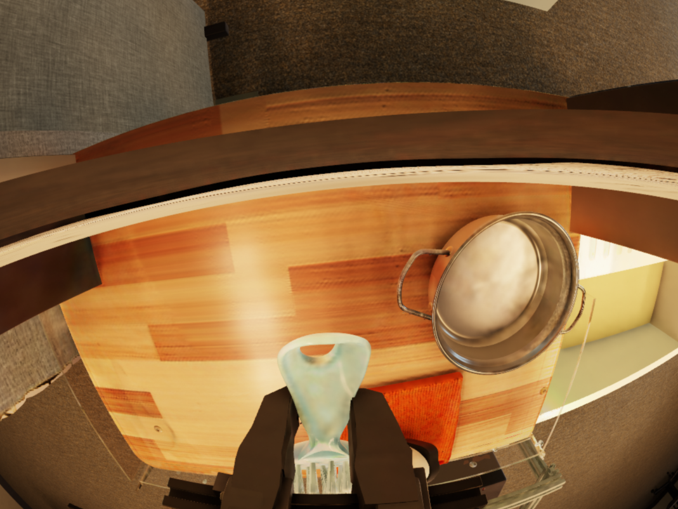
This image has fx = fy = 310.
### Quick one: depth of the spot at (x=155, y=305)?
17.2 cm

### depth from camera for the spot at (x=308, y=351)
18.3 cm

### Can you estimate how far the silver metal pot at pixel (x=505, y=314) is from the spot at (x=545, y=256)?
4.6 cm

